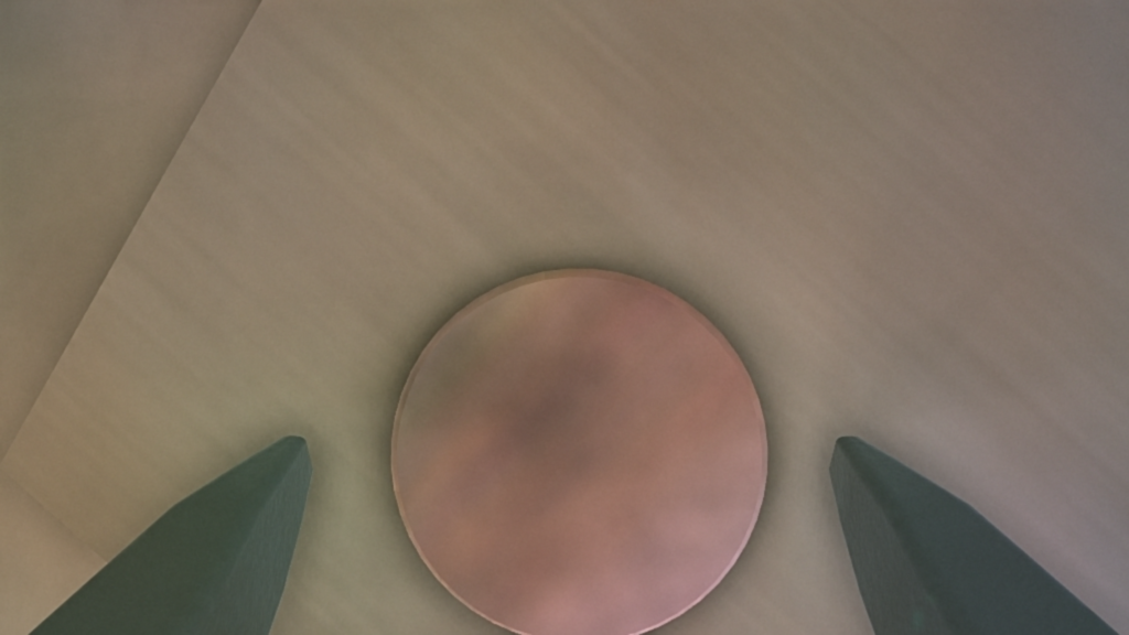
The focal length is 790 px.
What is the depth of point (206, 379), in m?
0.135
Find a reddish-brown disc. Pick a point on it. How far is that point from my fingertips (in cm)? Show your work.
Where the fingertips would meet: pixel (571, 472), depth ≈ 11.8 cm
Reddish-brown disc: pixel (624, 418), depth ≈ 12.7 cm
Ahead = object depth − fingertip depth = 12.7 − 11.8 = 0.9 cm
Right of the fingertips ≈ 0.9 cm
Down from the fingertips ≈ -0.7 cm
Total distance = √(ahead² + right² + down²) = √(0.9² + 0.9² + (-0.7)²) = 1.5 cm
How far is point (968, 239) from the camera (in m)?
0.132
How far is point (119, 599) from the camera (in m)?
0.088
